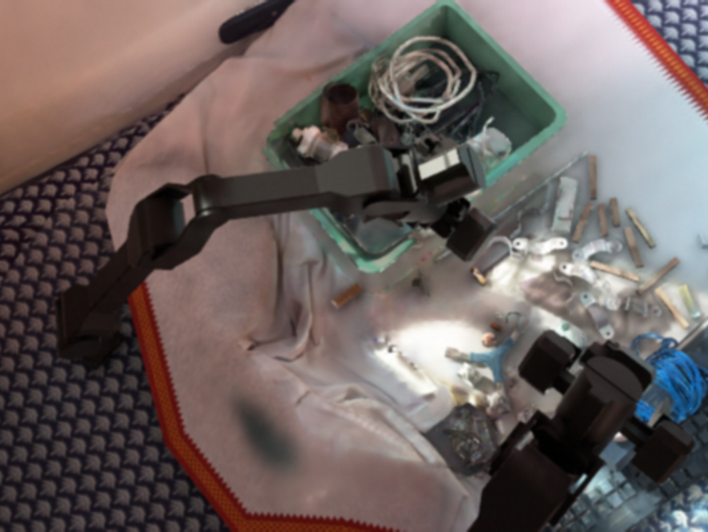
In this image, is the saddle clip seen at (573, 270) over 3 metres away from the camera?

No

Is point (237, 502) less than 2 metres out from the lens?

Yes

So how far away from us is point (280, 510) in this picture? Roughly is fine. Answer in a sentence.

That's 1.4 metres.

